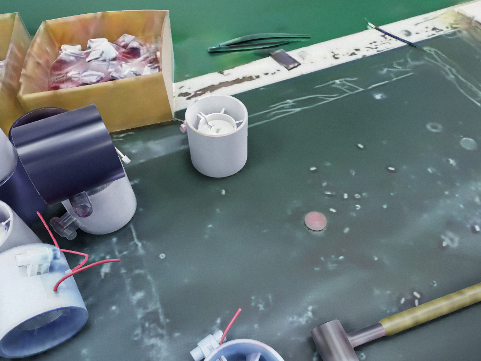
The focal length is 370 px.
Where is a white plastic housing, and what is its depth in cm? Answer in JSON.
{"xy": [211, 122], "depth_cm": 35.3}
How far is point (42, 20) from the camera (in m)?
0.550
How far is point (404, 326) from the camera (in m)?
0.263
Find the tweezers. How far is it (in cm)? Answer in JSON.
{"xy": [249, 45], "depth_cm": 50.8}
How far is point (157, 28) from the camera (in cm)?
46.2
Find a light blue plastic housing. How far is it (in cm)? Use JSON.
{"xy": [247, 352], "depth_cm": 23.3}
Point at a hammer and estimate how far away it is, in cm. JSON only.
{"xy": [341, 352], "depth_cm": 24.5}
